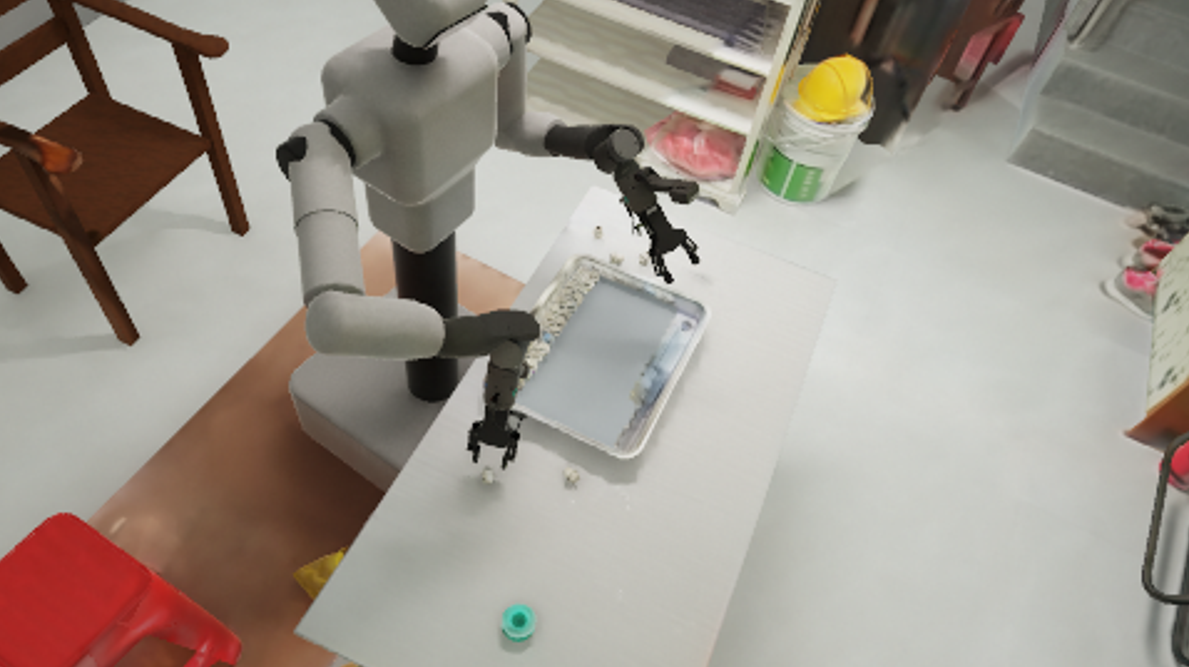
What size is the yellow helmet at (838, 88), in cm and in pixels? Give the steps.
Real size: about 24.0 cm
Endpoints: (816, 66), (866, 116)
Size in pixels = sqrt((866 - 816)^2 + (116 - 66)^2) = 71 px
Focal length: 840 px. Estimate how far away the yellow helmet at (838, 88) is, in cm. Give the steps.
Depth = focal length * real size / size in pixels = 840 * 24.0 / 71 = 283.9 cm
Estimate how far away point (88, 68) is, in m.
2.338
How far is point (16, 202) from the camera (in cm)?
212.7
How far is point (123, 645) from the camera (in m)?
1.543
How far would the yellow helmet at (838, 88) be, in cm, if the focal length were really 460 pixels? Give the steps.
Depth = focal length * real size / size in pixels = 460 * 24.0 / 71 = 155.5 cm
